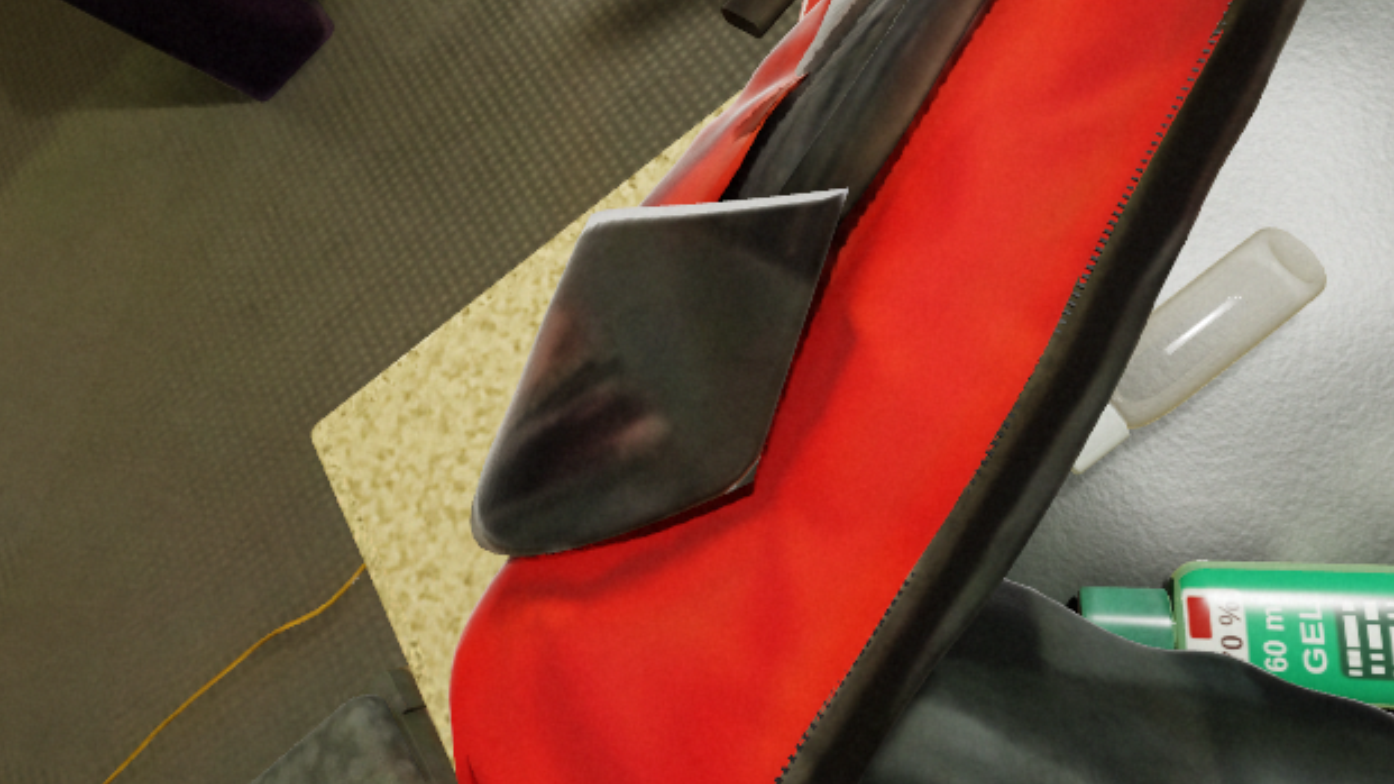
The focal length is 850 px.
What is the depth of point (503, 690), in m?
0.132
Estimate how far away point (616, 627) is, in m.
0.134
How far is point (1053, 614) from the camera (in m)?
0.221
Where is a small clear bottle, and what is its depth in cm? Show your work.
Location: (1213, 315)
Endpoints: (1180, 289), (1236, 361)
Size in pixels = √((1236 − 1180)² + (361 − 289)²) = 91 px
Actual size ≈ 2.7 cm
Distance = focal length × actual size / size in pixels = 850 × 2.7 / 91 = 25.2 cm
